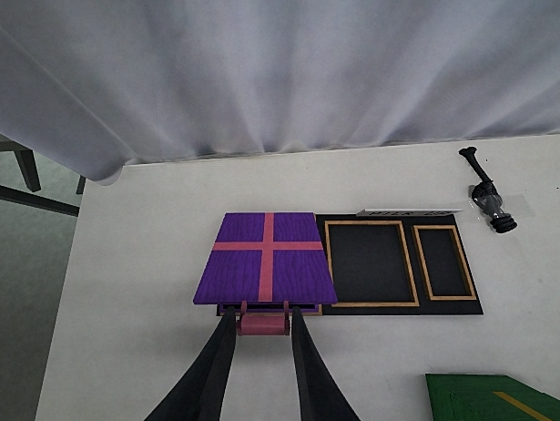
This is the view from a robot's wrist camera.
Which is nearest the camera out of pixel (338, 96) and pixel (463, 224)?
pixel (338, 96)

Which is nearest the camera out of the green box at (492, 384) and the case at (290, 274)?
case

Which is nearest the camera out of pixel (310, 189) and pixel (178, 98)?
pixel (178, 98)

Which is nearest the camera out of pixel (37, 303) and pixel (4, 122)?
pixel (4, 122)

